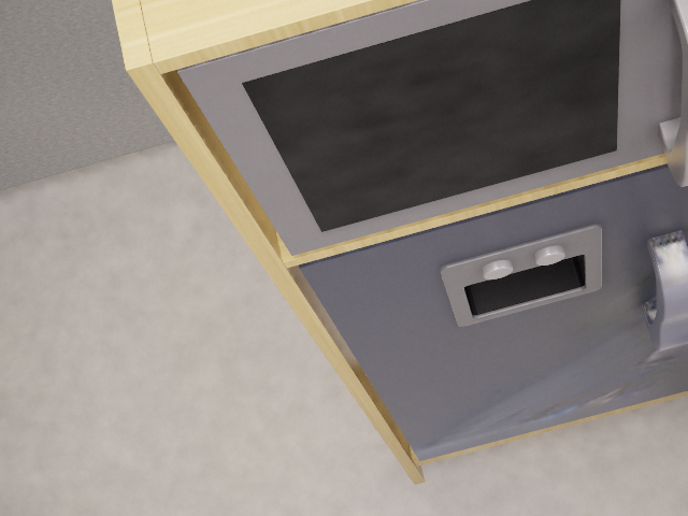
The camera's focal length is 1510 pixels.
For this image, determine the depth of pixel 525,357. In cm, please. 123.3 centimeters
What's the camera depth reading for pixel 295,387? In cm, please. 168.3 centimeters
Which one is more in the foreground, pixel 4,213 or pixel 298,84? pixel 298,84
ok so pixel 225,95 and pixel 300,309, which one is further away from the camera in this shot pixel 300,309
